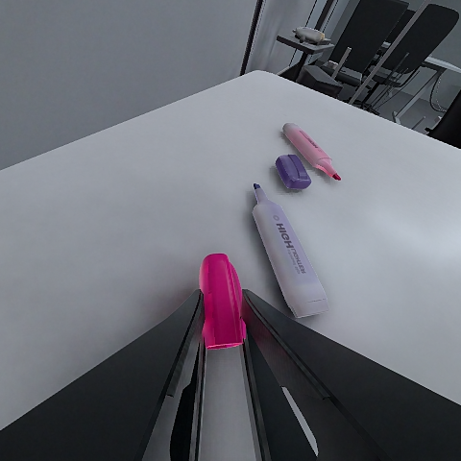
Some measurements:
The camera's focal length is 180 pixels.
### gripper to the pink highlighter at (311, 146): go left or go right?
Right.

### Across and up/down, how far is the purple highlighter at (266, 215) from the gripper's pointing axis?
3.7 cm to the right; 2.9 cm up.

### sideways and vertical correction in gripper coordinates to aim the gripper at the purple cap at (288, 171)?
7.0 cm to the right; 6.2 cm up.

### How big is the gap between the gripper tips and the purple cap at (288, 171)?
~14.4 cm.

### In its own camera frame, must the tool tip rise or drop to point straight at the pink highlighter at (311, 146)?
Up.

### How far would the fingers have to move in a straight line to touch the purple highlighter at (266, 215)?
~7.6 cm.

